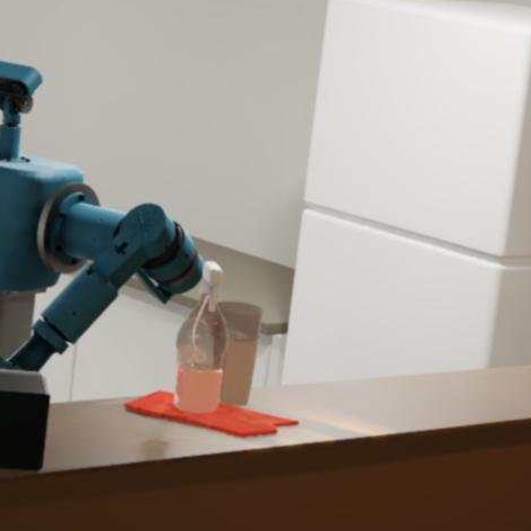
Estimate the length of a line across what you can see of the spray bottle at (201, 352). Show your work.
True size ≈ 7.5 cm
Edge pixels: (177, 349), (223, 356)
Size in the image = √((223 − 177)² + (356 − 349)²) = 47 px
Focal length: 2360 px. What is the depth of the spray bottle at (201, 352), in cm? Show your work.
Depth = focal length × true size ÷ size in the image = 2360 × 7.5 ÷ 47 = 376.6 cm
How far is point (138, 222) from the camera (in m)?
4.302
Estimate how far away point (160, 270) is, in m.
4.325
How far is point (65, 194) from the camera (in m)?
4.443
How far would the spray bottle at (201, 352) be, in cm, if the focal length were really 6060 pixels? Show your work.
Depth = focal length × true size ÷ size in the image = 6060 × 7.5 ÷ 47 = 967.0 cm
